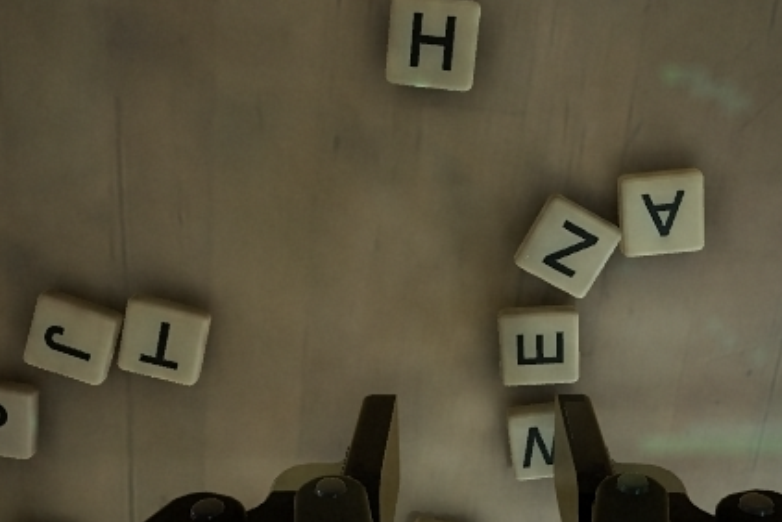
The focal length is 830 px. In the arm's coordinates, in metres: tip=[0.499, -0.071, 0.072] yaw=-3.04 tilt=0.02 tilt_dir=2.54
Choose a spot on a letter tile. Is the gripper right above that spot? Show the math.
Letter tile: at (668, 211)
Spot straight below the gripper: (475, 385)
Offset right in the image ≈ 0.044 m
Offset up in the image ≈ 0.046 m
Image right, in the arm's axes = (cos(yaw), sin(yaw)) = (cos(-3.04), sin(-3.04)) = (-0.995, -0.101)
Image up, in the arm's axes = (-sin(yaw), cos(yaw)) = (0.101, -0.995)
Move = offset right × image right + offset up × image up = 0.044 × (-0.995, -0.101) + 0.046 × (0.101, -0.995) = (-0.039, -0.050) m
Target = tip + move = (0.499, -0.071) + (-0.039, -0.050) = (0.460, -0.121) m
Length of the move = √((-0.039)² + (-0.050)²) = 0.063 m
Lined up (within 0.02 m)? 0.063 ≥ 0.02, so no
